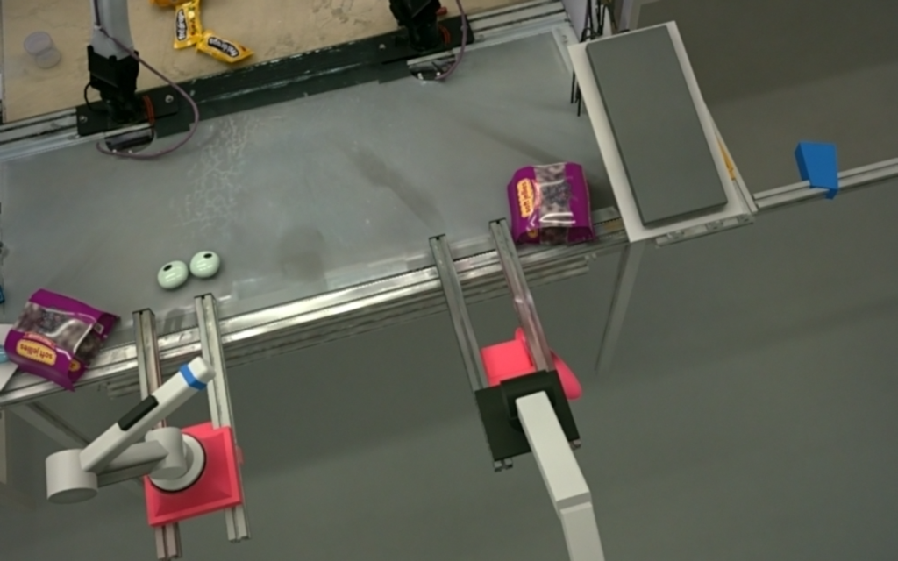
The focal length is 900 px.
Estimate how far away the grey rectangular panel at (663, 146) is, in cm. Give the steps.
Actual size ~ 28.9 cm
Endpoints: (626, 34), (686, 216)
Size in the image = sqrt((686 - 626)**2 + (216 - 34)**2) = 192 px
Depth = focal length * actual size / size in the image = 900 * 28.9 / 192 = 135.5 cm
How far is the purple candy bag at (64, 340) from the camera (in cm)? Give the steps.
Actual size ~ 14.1 cm
Endpoints: (16, 321), (97, 354)
Size in the image = sqrt((97 - 16)**2 + (354 - 321)**2) = 87 px
Depth = focal length * actual size / size in the image = 900 * 14.1 / 87 = 145.9 cm
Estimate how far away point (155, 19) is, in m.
1.912
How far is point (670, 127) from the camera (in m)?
1.298
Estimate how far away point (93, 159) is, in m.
1.750
